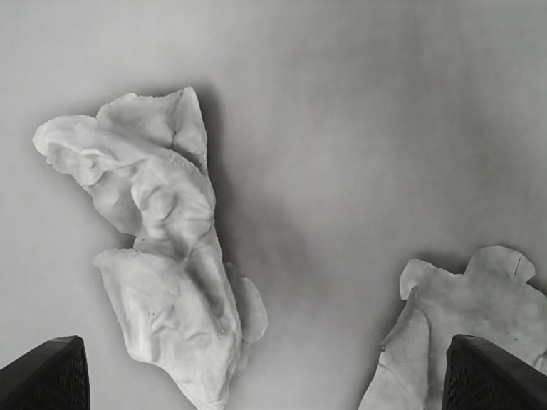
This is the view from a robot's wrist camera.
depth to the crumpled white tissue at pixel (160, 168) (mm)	169
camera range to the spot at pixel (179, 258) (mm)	196
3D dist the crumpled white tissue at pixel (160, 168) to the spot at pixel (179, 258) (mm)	37
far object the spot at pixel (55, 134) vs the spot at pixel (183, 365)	spot at pixel (183, 365)
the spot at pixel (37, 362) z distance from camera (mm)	98
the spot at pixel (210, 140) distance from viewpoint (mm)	202
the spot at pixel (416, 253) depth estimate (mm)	212
